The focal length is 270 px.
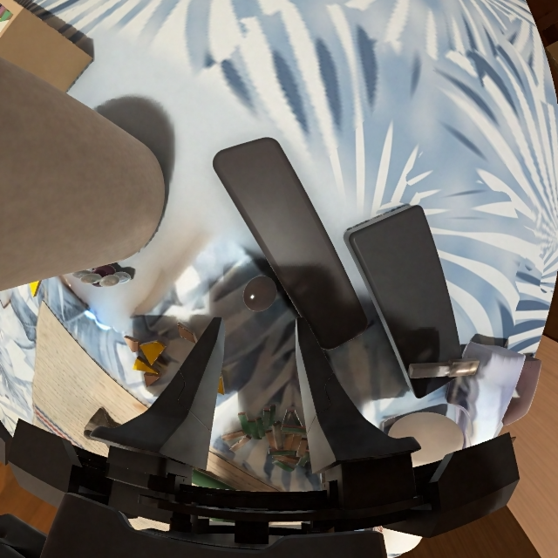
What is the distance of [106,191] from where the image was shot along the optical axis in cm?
9.0

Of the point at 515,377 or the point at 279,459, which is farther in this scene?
the point at 279,459

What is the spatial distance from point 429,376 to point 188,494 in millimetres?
150

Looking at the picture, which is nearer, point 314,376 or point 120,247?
point 314,376

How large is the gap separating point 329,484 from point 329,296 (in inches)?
3.81

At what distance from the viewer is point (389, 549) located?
0.166m

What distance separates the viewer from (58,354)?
17.5 cm

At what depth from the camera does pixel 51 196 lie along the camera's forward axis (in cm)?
6.1

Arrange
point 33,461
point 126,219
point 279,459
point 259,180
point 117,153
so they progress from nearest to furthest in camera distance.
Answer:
point 33,461, point 117,153, point 126,219, point 259,180, point 279,459

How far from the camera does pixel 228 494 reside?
73 mm

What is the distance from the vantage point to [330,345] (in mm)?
154

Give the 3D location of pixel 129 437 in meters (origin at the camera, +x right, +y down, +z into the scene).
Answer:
(-0.046, 0.049, 0.065)

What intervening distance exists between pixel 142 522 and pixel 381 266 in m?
0.416

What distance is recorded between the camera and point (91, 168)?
7.7 centimetres

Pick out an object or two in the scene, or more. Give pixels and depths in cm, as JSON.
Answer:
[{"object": "black case", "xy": [316, 269], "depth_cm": 14.5}, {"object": "brownish-grey disc", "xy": [255, 295], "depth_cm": 15.7}, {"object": "yellow tile shard", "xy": [158, 346], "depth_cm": 16.8}]

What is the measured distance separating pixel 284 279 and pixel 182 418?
88 millimetres

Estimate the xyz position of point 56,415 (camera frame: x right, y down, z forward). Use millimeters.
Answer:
(-233, 143, 191)

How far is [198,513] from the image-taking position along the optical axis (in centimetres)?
5.8
